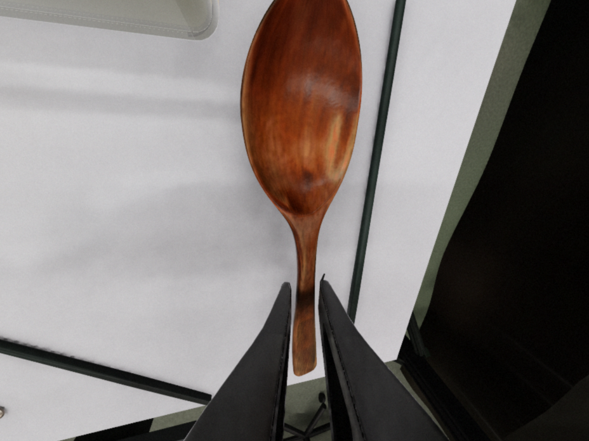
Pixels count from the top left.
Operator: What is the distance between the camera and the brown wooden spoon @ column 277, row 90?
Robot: Somewhere near 2.5 in.
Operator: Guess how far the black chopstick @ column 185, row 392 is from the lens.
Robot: Roughly 6.0 in from the viewpoint.
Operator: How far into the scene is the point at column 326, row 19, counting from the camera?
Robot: It's about 2.1 in away.
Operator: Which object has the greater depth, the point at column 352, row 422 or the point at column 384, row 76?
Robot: Probably the point at column 384, row 76.
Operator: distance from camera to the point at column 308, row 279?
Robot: 3.7 in.
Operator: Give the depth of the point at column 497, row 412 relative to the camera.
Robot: The depth is 38.2 in.
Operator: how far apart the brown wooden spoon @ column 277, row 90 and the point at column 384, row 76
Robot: Around 2.8 in, point to point.
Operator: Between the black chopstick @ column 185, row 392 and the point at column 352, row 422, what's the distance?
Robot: It comes to 6.8 in.
